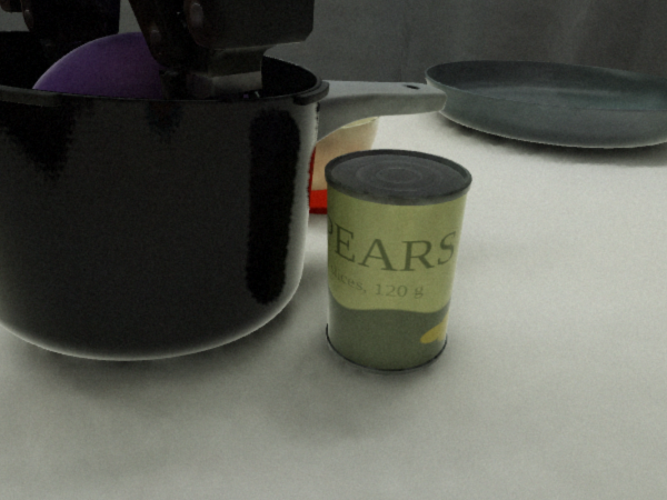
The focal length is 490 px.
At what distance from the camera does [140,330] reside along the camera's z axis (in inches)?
5.55

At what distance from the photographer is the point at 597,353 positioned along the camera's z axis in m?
0.167

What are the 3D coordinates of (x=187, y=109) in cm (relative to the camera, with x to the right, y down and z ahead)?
(-3.3, -3.2, 11.6)

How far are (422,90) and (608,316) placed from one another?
0.401ft

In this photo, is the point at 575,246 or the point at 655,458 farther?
the point at 575,246

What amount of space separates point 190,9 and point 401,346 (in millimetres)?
105

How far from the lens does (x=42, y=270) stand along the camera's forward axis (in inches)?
5.17

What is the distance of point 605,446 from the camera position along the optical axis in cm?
13.2

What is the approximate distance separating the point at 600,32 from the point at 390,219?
47.85 inches

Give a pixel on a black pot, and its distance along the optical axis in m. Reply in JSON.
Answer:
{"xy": [72, 191], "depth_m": 0.120}

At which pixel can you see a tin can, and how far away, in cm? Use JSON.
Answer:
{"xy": [379, 312], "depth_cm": 14.7}

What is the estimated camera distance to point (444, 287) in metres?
0.149

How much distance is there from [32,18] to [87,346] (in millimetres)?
106

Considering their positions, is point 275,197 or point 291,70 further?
point 291,70

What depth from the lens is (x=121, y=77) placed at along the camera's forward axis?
0.133 meters

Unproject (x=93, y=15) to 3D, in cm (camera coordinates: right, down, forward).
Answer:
(-8.0, -7.9, 17.7)

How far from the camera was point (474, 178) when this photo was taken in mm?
324

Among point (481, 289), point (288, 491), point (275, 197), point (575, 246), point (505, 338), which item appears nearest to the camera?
point (288, 491)

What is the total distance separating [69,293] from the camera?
13.4 centimetres
